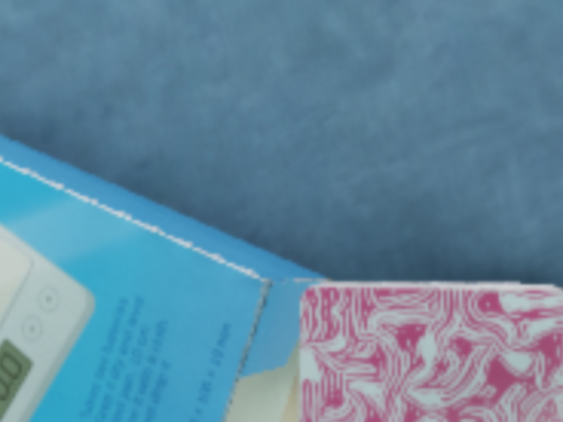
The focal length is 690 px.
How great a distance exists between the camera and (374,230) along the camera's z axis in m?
0.178

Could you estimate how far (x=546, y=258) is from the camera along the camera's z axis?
0.509 feet

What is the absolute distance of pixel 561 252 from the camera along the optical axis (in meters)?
0.153

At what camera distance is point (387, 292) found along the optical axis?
146mm

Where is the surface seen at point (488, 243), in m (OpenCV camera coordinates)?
(0.051, 0.008, 0.163)

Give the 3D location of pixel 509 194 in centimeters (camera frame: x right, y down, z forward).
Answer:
(5.6, -0.4, 16.0)

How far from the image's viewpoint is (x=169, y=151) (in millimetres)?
212

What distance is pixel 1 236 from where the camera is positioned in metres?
0.197

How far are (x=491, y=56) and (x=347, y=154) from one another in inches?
1.78

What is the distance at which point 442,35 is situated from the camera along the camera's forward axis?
17.1 cm

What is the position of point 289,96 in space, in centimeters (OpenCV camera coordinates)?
(0.4, -3.1, 19.3)

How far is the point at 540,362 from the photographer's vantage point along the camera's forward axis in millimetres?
138

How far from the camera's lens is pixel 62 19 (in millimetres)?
235
